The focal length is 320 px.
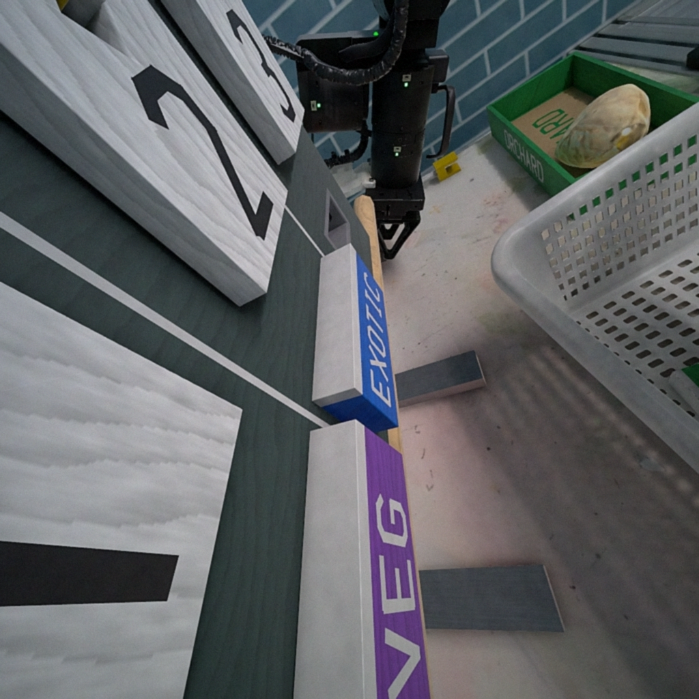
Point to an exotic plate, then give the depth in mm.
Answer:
(353, 330), 110 mm

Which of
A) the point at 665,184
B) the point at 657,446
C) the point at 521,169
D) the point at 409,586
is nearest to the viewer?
the point at 409,586

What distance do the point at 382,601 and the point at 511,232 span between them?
10.58 inches

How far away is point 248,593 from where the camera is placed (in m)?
0.06

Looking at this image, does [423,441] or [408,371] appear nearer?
[423,441]

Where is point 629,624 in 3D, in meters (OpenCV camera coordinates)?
(0.168, 0.165, 0.191)

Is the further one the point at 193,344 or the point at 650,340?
the point at 650,340

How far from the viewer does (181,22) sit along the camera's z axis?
0.10 m

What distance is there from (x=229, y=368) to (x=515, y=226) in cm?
26.5

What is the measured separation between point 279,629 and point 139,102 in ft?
0.36

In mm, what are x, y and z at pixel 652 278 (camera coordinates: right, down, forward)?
(269, -63, 282)

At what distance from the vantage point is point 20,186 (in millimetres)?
50

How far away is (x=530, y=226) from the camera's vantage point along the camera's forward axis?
10.01 inches

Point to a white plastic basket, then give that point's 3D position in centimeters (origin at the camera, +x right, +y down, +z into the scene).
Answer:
(523, 285), at (12.4, -4.5, 22.5)

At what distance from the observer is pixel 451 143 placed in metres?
0.62

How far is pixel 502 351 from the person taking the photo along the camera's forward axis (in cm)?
32.2

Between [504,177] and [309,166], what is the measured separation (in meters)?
0.40

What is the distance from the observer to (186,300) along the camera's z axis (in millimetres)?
71

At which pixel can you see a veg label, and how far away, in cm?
(360,495), 7.8 cm

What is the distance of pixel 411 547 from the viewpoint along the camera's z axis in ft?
0.31
